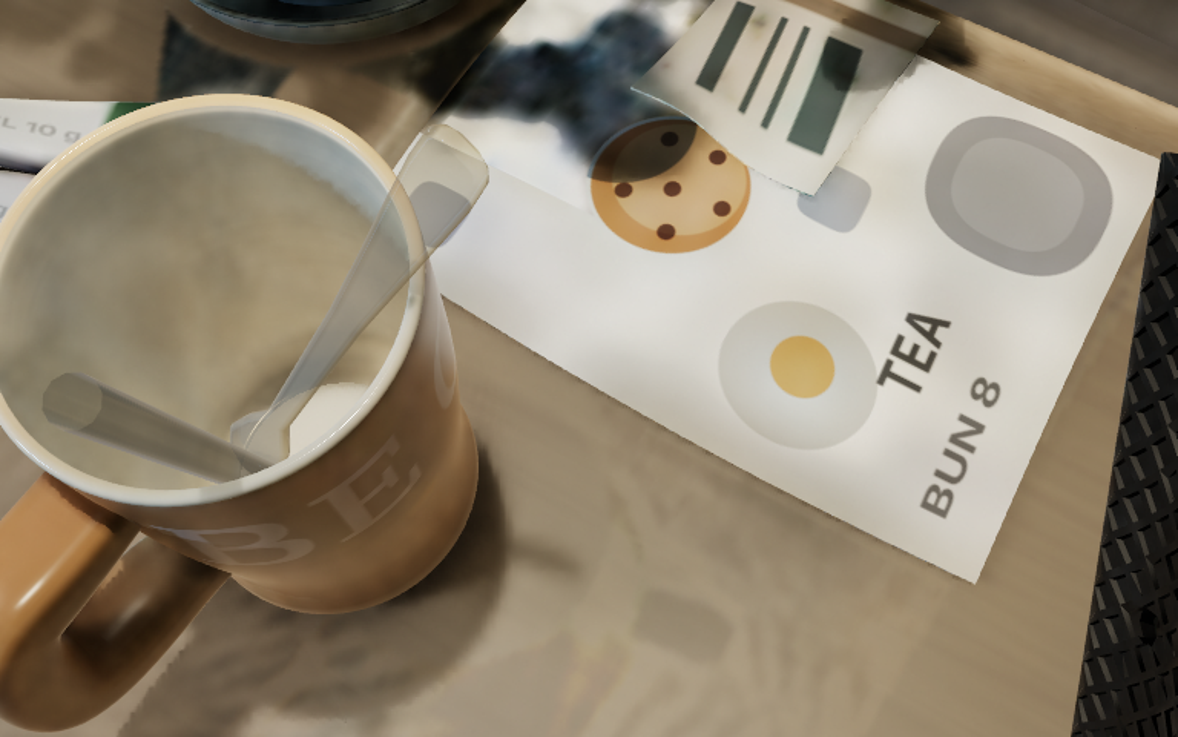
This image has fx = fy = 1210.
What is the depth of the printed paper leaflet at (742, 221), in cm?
38.5
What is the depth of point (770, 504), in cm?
35.0
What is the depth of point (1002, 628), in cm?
33.3
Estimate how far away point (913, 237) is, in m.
0.380
